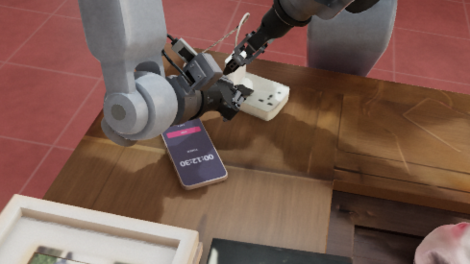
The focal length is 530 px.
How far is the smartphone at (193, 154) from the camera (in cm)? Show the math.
Real span ≈ 7.7 cm
Opposite edges: (172, 163), (214, 146)
Span in the image = √((214 − 172)² + (163 − 146)²) = 45 px
Distance = focal length × real span / span in the image = 530 × 7.7 / 45 = 90.7 cm
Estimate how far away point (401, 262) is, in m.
0.818
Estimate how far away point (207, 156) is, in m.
0.880
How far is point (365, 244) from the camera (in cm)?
83.7
